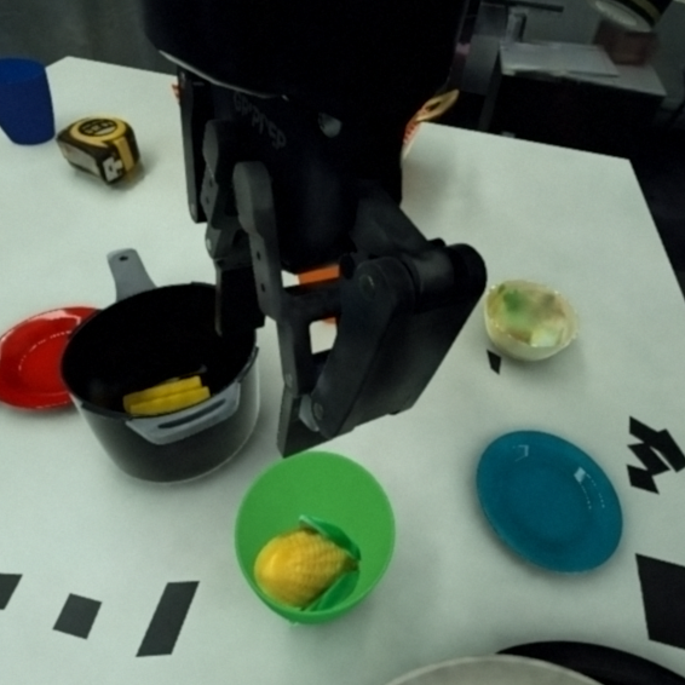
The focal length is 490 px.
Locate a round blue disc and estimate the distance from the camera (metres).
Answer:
(539, 470), 0.352 metres

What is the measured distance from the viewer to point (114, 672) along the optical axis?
0.882 feet

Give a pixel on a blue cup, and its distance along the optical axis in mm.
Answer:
[10,98], 544 mm

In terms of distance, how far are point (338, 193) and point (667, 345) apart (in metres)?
0.464

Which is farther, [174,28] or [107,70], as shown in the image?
[107,70]

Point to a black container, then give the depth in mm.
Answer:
(161,338), 371 mm

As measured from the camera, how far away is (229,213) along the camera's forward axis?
0.165m

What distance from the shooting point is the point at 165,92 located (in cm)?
72.9

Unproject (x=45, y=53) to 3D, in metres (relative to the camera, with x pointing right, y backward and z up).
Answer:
(-0.678, -1.106, 0.669)

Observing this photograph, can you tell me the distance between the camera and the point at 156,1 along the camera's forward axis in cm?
9.1

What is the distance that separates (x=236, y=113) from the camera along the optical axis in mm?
136

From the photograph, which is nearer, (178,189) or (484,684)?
(484,684)

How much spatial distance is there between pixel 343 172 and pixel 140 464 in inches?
10.18

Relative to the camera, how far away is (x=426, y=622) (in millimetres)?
290

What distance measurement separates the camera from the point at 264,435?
36.2 centimetres

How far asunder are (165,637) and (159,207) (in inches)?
16.35

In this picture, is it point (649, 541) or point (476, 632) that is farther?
point (649, 541)

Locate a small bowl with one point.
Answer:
(516, 332)

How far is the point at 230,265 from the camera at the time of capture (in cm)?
19.3

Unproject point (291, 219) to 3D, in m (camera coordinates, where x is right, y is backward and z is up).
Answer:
(-0.013, -0.123, 0.032)

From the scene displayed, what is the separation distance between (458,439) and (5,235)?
471mm

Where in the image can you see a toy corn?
[287, 574]
